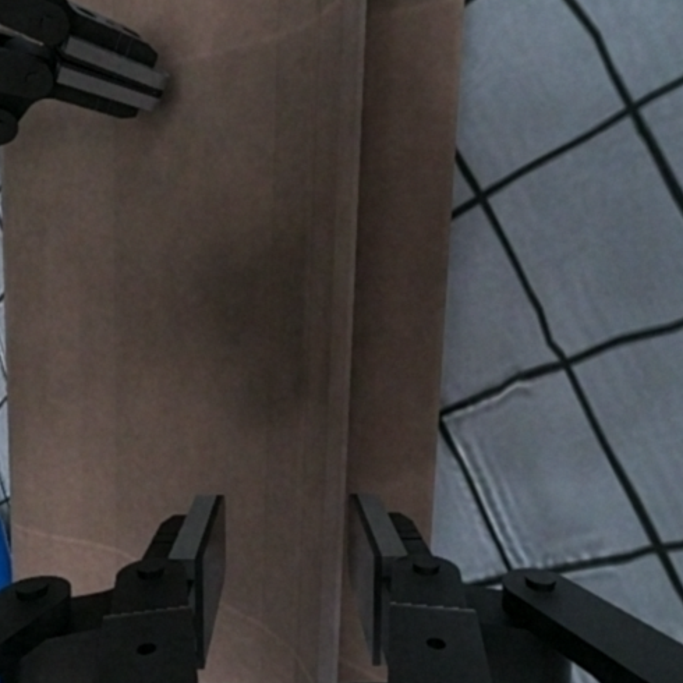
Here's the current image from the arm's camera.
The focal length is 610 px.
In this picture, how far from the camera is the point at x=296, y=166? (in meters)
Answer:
0.185m
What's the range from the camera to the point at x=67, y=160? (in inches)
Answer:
9.6in
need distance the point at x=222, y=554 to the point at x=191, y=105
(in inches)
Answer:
6.0in
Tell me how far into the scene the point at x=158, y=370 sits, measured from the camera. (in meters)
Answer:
0.235m
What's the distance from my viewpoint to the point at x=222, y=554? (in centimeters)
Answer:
14.4cm
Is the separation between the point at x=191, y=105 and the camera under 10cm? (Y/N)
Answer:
N
